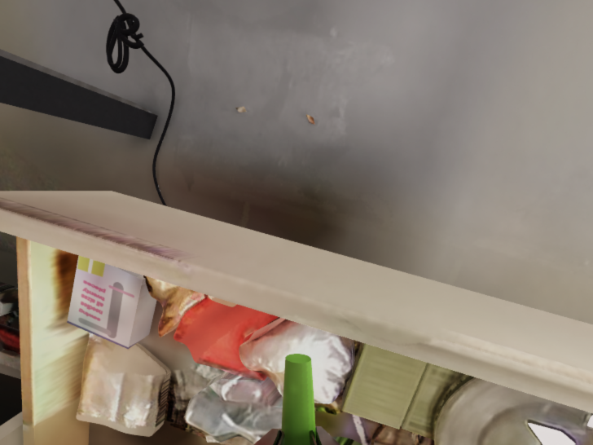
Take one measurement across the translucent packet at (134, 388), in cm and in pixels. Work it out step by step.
True size ≈ 9.2 cm
Edge pixels: (82, 377), (167, 395)
Size in the image = √((167 − 82)² + (395 − 377)²) = 87 px
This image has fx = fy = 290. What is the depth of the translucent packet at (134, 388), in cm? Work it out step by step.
Depth = focal length × true size ÷ size in the image = 290 × 9.2 ÷ 87 = 30.7 cm
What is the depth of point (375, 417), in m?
0.270
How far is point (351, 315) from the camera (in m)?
0.173
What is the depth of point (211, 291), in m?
0.185
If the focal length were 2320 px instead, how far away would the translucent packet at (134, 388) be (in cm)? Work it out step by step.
Depth = focal length × true size ÷ size in the image = 2320 × 9.2 ÷ 87 = 245.3 cm
